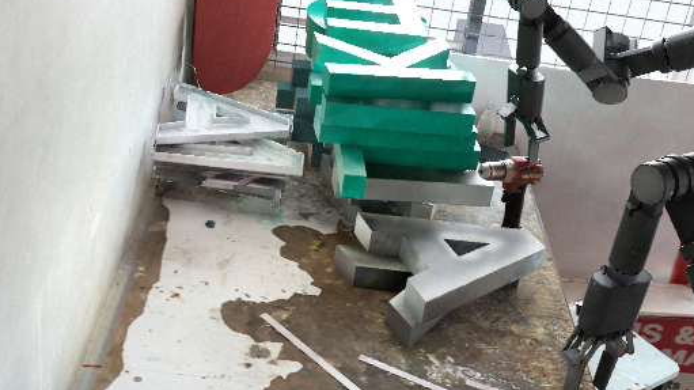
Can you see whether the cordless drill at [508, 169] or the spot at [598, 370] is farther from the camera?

The cordless drill at [508, 169] sits farther back.

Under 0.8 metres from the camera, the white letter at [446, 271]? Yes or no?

no

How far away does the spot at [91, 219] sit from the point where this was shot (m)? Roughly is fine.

1.6 metres or so.

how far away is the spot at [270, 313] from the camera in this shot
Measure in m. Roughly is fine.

Maybe 1.8 metres.

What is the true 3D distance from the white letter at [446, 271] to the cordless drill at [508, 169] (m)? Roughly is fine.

Looks like 0.3 metres.

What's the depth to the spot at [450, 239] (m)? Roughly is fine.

Depth: 2.0 metres.

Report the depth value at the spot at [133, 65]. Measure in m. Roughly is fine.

It's about 1.8 metres away.

